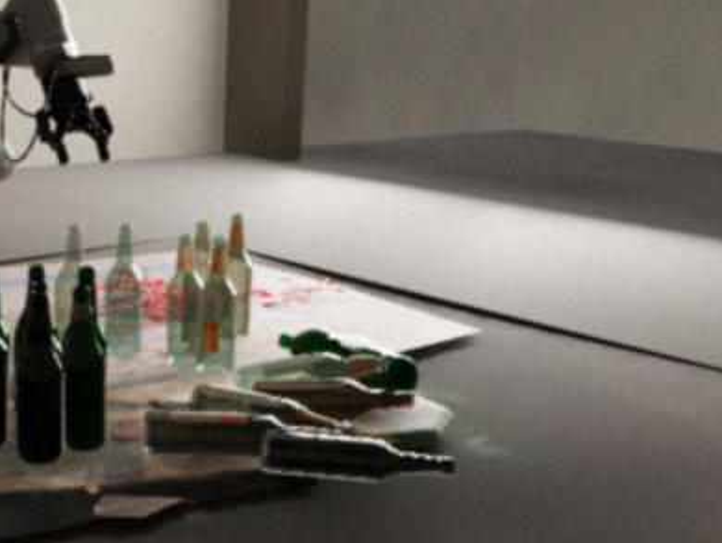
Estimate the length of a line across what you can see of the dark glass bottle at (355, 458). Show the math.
Physical span ≈ 27.9 cm
Edge pixels: (261, 451), (453, 467)
Span in the image = sqrt((453 - 261)^2 + (467 - 451)^2) = 193 px
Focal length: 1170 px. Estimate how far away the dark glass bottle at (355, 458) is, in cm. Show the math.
Distance = focal length * physical span / span in the image = 1170 * 27.9 / 193 = 169.1 cm
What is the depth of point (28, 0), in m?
2.09
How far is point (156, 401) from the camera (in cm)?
200.7
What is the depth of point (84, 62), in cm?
204.9
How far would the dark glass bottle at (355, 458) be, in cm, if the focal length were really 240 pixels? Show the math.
Distance = focal length * physical span / span in the image = 240 * 27.9 / 193 = 34.7 cm
